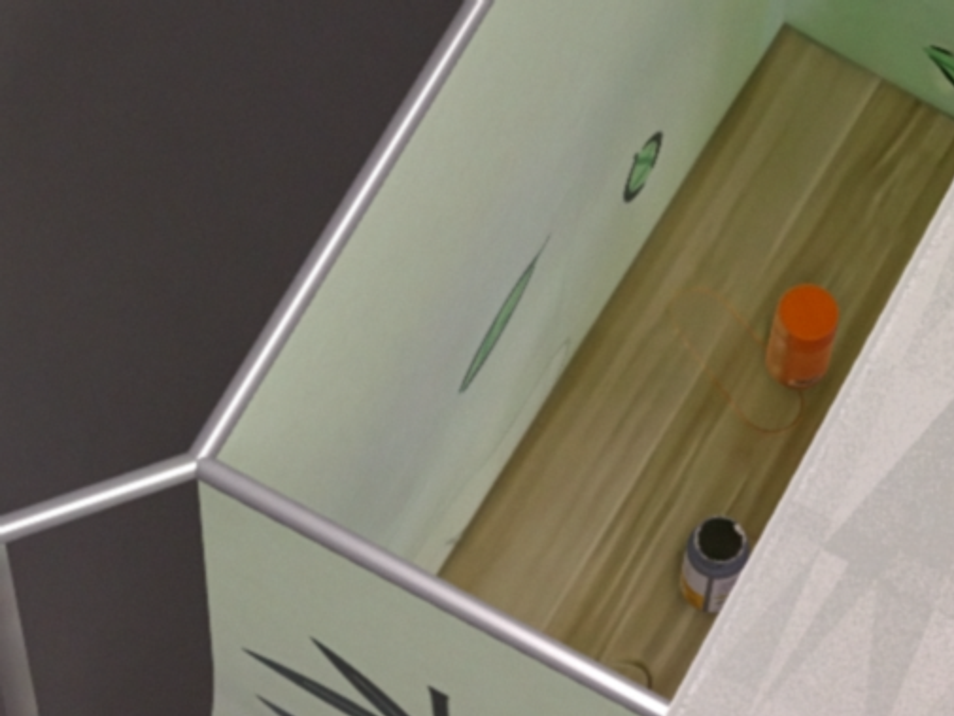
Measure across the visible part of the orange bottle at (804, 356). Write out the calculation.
Actual size: about 5.3 cm
Edge pixels: (767, 350), (829, 360)
Size in the image = sqrt((829 - 767)^2 + (360 - 350)^2) = 63 px
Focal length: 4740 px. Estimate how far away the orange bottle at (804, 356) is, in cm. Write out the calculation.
Distance from the camera = focal length * actual size / size in the image = 4740 * 5.3 / 63 = 398.8 cm
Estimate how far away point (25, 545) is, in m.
4.704
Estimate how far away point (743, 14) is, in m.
3.899
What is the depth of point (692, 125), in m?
3.949
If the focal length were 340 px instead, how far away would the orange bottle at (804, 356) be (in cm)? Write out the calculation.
Distance from the camera = focal length * actual size / size in the image = 340 * 5.3 / 63 = 28.6 cm
